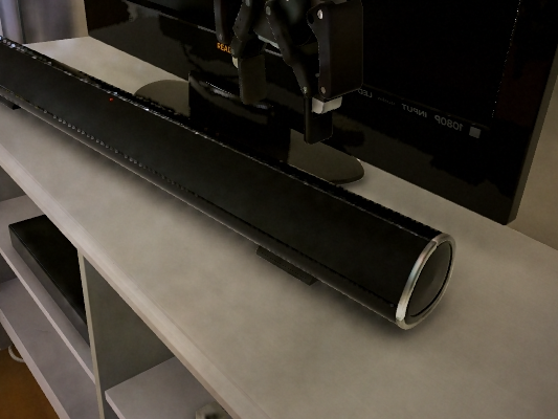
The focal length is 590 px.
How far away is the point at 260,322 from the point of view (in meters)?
0.461

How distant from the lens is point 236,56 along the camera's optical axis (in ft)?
1.503

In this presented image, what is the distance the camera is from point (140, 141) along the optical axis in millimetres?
613

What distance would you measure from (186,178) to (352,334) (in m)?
0.224

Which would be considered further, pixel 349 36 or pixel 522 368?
pixel 522 368

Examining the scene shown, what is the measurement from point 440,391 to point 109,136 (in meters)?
0.432

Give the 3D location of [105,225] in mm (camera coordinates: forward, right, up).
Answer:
(570, -169, -16)

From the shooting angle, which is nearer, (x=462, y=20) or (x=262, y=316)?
(x=262, y=316)

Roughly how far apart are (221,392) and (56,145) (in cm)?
44.7

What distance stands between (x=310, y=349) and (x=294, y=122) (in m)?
0.329

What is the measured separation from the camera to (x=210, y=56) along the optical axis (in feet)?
2.530

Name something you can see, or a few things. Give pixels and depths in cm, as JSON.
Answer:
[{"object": "black soundbar", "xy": [265, 208], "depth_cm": 50.8}]

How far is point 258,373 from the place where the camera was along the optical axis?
0.414 m

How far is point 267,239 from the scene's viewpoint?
51.0 cm

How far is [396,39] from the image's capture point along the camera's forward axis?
566mm

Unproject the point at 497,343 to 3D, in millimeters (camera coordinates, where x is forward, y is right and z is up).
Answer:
(456, 167, -102)

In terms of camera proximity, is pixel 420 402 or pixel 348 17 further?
pixel 420 402

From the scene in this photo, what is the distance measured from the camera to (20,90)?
76.5cm
